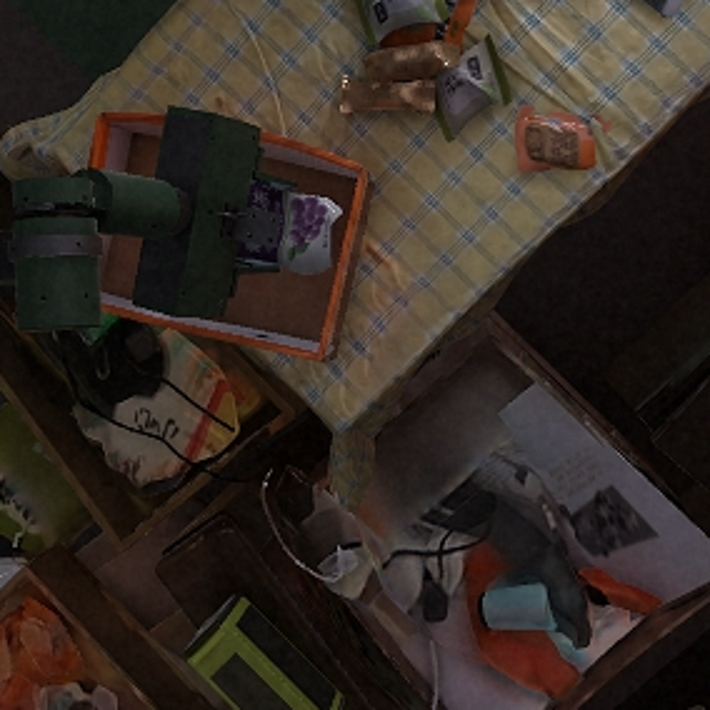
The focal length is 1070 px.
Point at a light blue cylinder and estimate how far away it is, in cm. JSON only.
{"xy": [521, 611], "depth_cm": 114.9}
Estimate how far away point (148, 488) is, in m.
1.229
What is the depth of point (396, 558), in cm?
121.9
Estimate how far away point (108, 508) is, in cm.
118.3
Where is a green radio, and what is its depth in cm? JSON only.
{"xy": [296, 693], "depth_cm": 100.6}
